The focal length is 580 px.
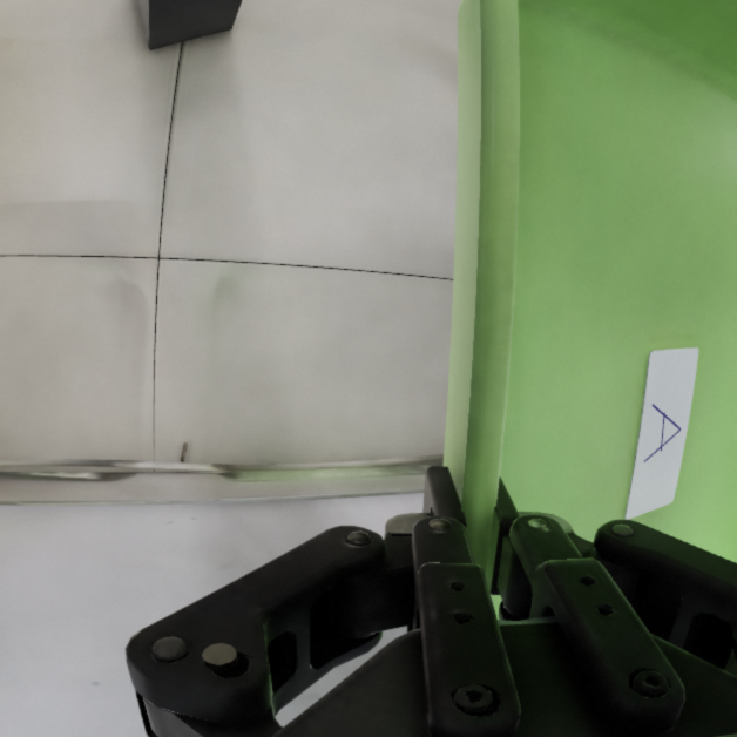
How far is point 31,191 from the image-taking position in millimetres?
639

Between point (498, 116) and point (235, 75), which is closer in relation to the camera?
point (498, 116)

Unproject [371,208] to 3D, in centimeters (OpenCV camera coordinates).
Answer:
(0.4, -22.4, 79.9)

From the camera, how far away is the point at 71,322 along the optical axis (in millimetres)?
688

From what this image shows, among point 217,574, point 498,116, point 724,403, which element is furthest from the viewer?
point 217,574

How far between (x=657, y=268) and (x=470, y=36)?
4.73 inches

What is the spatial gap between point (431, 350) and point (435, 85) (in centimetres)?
40.1

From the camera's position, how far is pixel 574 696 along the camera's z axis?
72 millimetres

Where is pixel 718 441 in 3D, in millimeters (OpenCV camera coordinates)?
(176, 35, 256)

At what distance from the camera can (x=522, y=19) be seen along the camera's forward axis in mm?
164

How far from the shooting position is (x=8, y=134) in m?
0.613

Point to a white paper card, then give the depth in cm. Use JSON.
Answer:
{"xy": [681, 370], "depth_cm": 22.6}

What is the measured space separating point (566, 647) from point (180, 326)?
72.0cm

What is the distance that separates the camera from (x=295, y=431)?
2.689 feet

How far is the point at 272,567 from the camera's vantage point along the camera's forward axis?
0.104m

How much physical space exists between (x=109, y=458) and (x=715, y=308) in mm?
730

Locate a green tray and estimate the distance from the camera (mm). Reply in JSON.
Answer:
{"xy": [619, 44], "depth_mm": 182}

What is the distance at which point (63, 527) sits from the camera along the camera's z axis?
0.570 meters

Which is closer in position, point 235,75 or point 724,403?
point 724,403
